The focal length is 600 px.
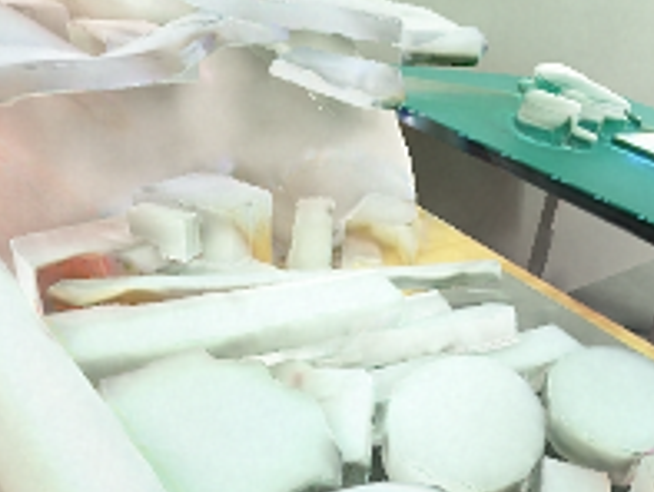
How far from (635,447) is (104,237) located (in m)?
0.269

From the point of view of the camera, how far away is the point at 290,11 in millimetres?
329

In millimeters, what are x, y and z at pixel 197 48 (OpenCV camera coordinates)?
(-46, -81, 303)

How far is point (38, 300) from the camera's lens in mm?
313

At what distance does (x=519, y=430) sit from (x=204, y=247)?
18.6cm

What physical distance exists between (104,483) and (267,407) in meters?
0.070

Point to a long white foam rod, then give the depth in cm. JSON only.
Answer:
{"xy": [54, 443], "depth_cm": 18.4}

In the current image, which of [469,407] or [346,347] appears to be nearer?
[469,407]

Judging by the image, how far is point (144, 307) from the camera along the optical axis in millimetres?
297

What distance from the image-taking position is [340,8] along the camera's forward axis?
13.49 inches

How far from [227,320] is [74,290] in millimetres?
59

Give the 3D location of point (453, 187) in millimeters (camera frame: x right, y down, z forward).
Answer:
(312, -137, 1442)

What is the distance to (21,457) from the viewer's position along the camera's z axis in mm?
185

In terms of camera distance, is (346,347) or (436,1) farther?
(436,1)

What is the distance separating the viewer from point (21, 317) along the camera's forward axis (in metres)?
0.226

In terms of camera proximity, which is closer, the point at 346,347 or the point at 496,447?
the point at 496,447

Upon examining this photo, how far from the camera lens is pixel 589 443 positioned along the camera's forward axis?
0.254 m

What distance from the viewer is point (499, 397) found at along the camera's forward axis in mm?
268
